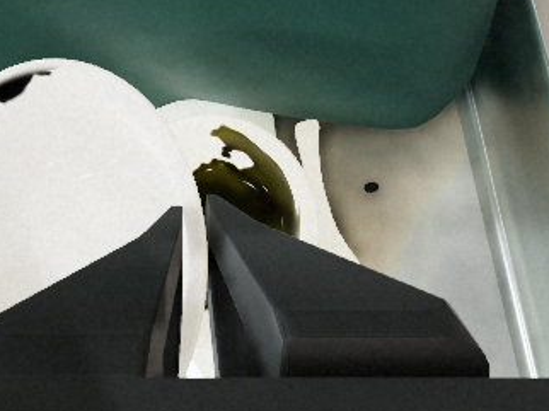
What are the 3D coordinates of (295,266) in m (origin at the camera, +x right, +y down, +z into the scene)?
(0.002, 0.007, 0.063)

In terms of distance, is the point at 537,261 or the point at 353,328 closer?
the point at 353,328

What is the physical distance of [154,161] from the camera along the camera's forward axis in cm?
14.7

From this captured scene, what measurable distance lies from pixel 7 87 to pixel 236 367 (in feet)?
0.353

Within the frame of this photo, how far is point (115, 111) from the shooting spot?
131 millimetres

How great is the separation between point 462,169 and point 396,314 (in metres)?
0.221

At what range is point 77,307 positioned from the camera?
53 millimetres

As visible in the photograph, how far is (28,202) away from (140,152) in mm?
54

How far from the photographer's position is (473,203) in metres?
0.255

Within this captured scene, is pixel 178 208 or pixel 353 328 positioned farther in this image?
pixel 178 208

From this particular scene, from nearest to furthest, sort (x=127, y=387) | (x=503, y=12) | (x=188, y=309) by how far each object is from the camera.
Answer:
(x=127, y=387), (x=188, y=309), (x=503, y=12)

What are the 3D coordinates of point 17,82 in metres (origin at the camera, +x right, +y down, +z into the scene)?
(-0.080, -0.038, 0.131)

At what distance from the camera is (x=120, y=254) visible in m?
0.074

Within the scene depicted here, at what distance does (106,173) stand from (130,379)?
0.131 metres

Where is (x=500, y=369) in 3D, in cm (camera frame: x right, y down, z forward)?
(9.8, 7.2, 25.2)

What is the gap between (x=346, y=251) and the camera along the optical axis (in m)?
0.261

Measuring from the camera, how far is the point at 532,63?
0.197 m

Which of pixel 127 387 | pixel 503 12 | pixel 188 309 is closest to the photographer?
pixel 127 387

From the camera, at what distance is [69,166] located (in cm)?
16.3

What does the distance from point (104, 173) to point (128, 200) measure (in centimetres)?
1.4

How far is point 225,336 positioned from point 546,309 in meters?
0.176

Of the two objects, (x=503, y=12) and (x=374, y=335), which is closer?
(x=374, y=335)

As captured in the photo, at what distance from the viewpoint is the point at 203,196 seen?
11.06 inches
